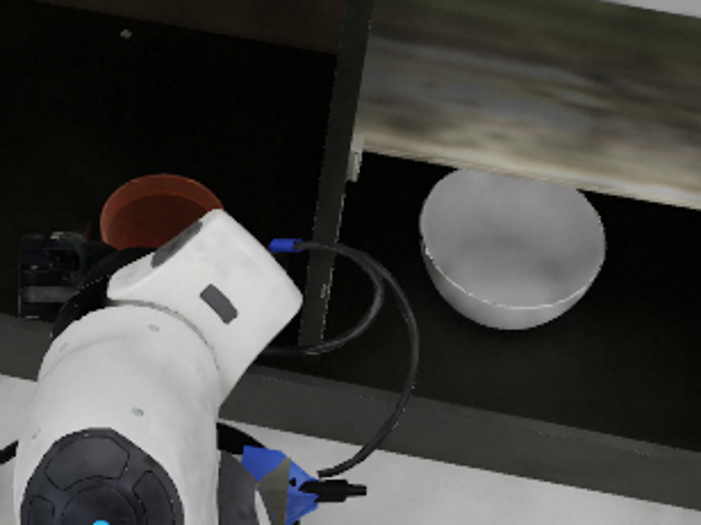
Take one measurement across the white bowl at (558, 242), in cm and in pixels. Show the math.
Actual span ≈ 11.3 cm
Edge pixels: (419, 237), (600, 269)
Span in pixels = √((600 − 419)² + (269 − 237)²) = 184 px
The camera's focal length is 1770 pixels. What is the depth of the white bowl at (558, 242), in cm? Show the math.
Depth = focal length × actual span / span in pixels = 1770 × 11.3 / 184 = 108.7 cm
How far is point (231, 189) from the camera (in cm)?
117.3
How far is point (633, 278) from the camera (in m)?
1.136
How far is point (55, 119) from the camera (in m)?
1.209
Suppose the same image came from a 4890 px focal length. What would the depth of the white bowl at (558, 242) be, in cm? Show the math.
Depth = focal length × actual span / span in pixels = 4890 × 11.3 / 184 = 300.3 cm
